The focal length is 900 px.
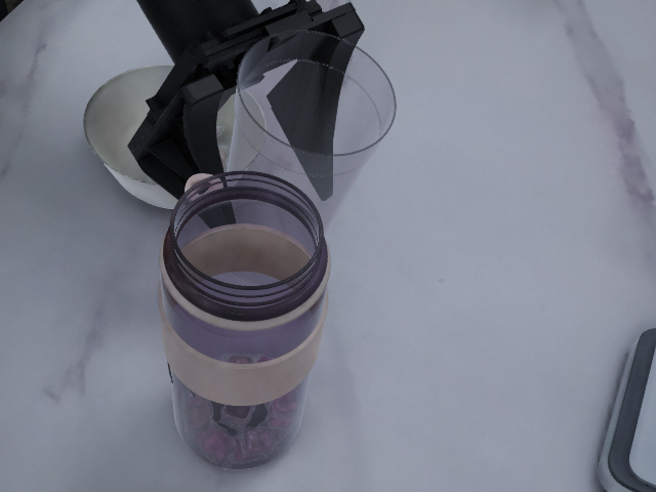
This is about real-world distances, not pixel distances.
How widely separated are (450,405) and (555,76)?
1.071 feet

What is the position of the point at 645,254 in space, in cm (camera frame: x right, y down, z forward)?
(23.5, 0.6, 66.2)

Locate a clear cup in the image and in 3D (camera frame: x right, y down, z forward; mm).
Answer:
(299,122), at (-17, -74, 545)

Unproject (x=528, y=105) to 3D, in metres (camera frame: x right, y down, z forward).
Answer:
(0.165, -0.116, 0.737)

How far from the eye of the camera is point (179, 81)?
502 mm

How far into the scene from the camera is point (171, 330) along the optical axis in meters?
0.424

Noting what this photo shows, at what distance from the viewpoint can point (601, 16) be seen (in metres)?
0.810

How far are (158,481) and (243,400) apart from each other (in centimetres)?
12.1

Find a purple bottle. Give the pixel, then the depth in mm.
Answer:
(276, 306), 392 mm

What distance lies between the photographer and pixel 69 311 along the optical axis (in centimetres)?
58.8

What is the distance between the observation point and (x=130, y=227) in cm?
63.0

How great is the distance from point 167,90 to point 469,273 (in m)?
0.251

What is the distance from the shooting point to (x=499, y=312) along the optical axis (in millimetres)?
621

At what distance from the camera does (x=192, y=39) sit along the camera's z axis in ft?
1.634

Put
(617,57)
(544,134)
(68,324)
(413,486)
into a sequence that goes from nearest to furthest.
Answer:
1. (413,486)
2. (68,324)
3. (544,134)
4. (617,57)

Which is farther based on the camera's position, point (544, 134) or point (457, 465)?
point (544, 134)

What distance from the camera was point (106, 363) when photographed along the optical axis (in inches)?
22.45

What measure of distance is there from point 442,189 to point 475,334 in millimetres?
124
